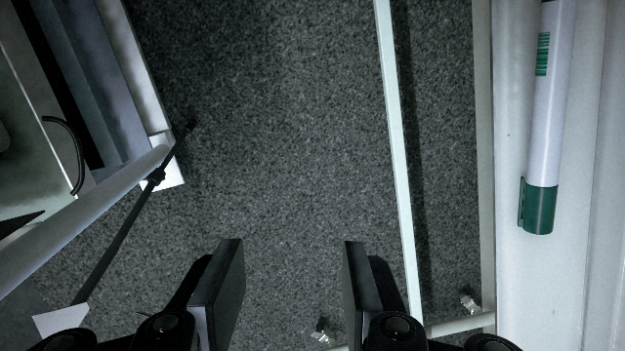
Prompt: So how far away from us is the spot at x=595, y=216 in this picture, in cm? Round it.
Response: Roughly 24 centimeters.

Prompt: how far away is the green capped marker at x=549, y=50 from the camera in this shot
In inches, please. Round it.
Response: 7 inches or so.

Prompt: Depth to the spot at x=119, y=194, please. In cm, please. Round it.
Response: I'd say 53 centimeters.

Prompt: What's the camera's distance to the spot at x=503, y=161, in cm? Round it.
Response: It's 22 centimeters away.

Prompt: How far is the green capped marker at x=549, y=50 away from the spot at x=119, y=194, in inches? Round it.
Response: Estimated: 22 inches.

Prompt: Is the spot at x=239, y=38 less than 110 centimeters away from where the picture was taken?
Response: yes

